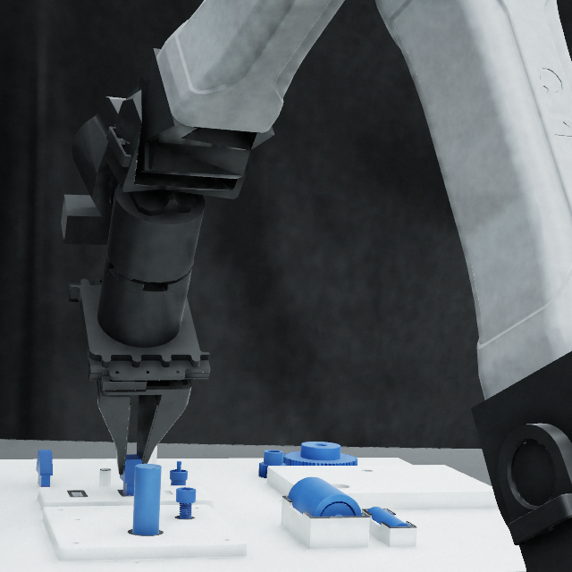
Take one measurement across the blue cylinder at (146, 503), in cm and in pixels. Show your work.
Physical size ≈ 4.3 cm
Endpoints: (145, 535), (148, 463)
Size in the image = √((148 - 145)² + (535 - 463)²) = 72 px
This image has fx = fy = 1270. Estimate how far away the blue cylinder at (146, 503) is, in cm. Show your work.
Distance = focal length × physical size / size in the image = 1270 × 4.3 / 72 = 75.8 cm
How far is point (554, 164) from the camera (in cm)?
48.4
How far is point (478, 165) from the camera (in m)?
0.50
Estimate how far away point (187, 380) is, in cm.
84.8
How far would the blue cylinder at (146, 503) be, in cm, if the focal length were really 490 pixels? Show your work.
Distance = focal length × physical size / size in the image = 490 × 4.3 / 72 = 29.3 cm
